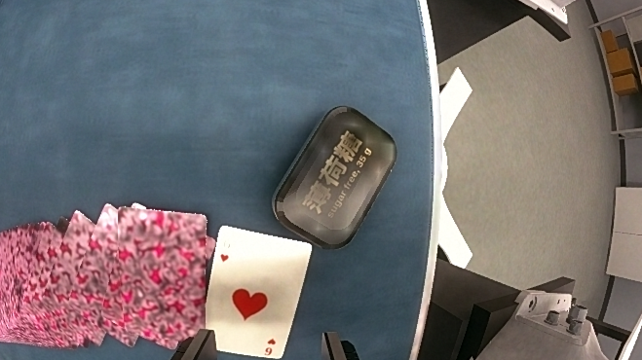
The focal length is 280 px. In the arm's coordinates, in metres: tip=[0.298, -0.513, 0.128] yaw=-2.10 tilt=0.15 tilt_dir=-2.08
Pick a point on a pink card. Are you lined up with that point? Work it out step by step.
Pink card: at (148, 304)
Spot straight below the gripper: (262, 314)
Offset right in the image ~ -0.073 m
Offset up in the image ~ 0.007 m
Image right, in the arm's axes = (cos(yaw), sin(yaw)) = (cos(-2.10), sin(-2.10)) = (-0.505, -0.863)
Image up, in the arm's axes = (-sin(yaw), cos(yaw)) = (0.863, -0.505)
Move = offset right * image right + offset up * image up = -0.073 * (-0.505, -0.863) + 0.007 * (0.863, -0.505) = (0.043, 0.059) m
New position = tip + move = (0.298, -0.513) + (0.043, 0.059) = (0.341, -0.454) m
Distance to move = sqrt(0.043**2 + 0.059**2) = 0.073 m
Lined up (within 0.02 m)? 0.073 >= 0.02, so no
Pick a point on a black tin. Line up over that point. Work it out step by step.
Black tin: at (335, 170)
Spot straight below the gripper: (262, 314)
Offset right in the image ~ 0.038 m
Offset up in the image ~ 0.090 m
Image right, in the arm's axes = (cos(yaw), sin(yaw)) = (cos(-2.10), sin(-2.10)) = (-0.505, -0.863)
Image up, in the arm's axes = (-sin(yaw), cos(yaw)) = (0.863, -0.505)
Move = offset right * image right + offset up * image up = 0.038 * (-0.505, -0.863) + 0.090 * (0.863, -0.505) = (0.058, -0.078) m
New position = tip + move = (0.298, -0.513) + (0.058, -0.078) = (0.356, -0.591) m
Distance to move = sqrt(0.058**2 + (-0.078)**2) = 0.097 m
Lined up before the move (within 0.02 m)? 0.097 >= 0.02, so no
